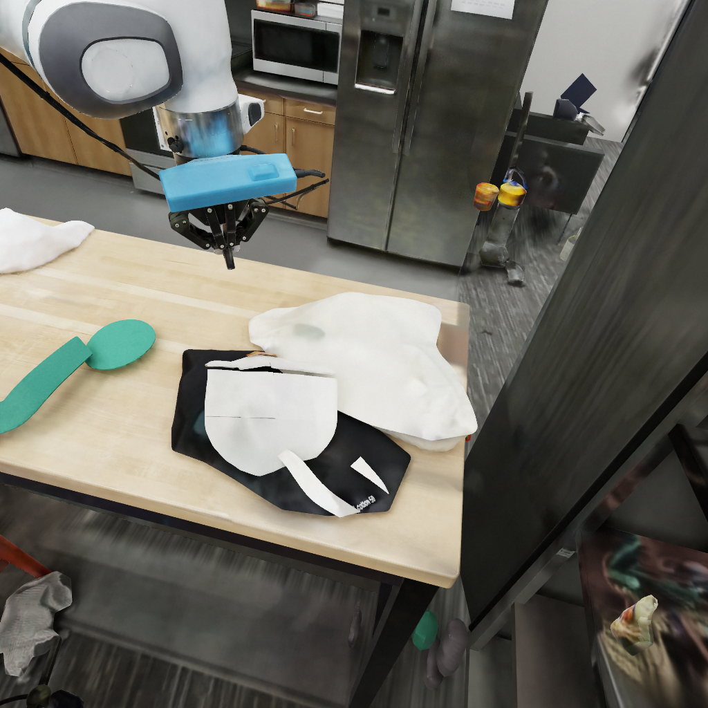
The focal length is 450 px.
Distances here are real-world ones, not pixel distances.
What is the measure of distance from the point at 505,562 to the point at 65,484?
3.500 ft

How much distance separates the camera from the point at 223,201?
1.565ft

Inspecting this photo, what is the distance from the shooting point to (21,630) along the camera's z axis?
4.175 feet

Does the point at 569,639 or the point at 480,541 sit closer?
the point at 569,639

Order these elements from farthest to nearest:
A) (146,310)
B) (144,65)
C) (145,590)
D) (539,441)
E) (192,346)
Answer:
1. (145,590)
2. (539,441)
3. (146,310)
4. (192,346)
5. (144,65)

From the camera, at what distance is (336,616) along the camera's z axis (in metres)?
1.459

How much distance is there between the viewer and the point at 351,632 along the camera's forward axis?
1365 mm

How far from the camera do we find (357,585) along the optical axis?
5.026 ft

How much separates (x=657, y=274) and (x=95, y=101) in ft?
2.620

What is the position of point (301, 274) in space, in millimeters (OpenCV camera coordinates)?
(-119, -179, 1026)

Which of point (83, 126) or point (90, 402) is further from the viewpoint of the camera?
point (90, 402)

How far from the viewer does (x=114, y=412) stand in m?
0.704

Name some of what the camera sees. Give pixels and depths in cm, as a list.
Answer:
- white cloth [17, 234]: 91.2 cm
- green felt strap [119, 344]: 78.1 cm

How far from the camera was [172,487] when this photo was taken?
62.3 cm

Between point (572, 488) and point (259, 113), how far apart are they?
89.1cm

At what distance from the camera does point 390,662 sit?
2.960 ft

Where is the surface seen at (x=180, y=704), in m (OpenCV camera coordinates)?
(-0.479, 0.969, 1.257)

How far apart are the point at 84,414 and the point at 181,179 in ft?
1.416
